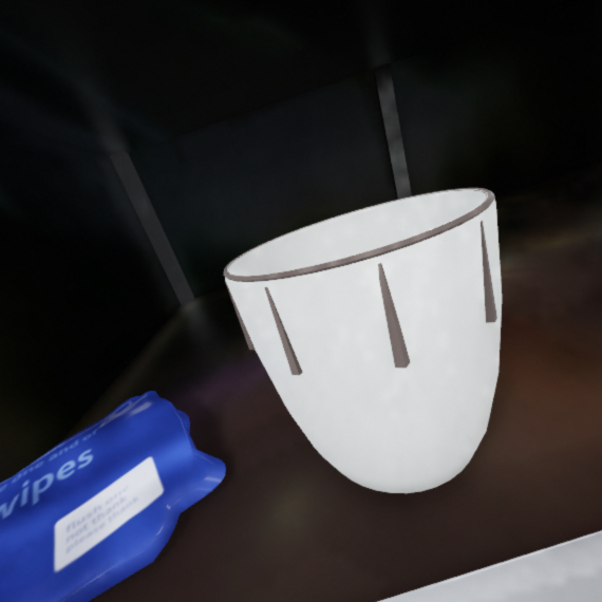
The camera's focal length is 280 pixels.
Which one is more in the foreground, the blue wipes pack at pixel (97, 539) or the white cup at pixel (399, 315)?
the white cup
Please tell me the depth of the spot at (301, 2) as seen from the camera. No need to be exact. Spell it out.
nineteen centimetres
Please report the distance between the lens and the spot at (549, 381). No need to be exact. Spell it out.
eleven centimetres
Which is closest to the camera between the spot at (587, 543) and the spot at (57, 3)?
the spot at (587, 543)
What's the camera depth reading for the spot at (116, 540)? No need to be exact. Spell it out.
nine centimetres
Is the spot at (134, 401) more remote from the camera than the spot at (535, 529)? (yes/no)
yes
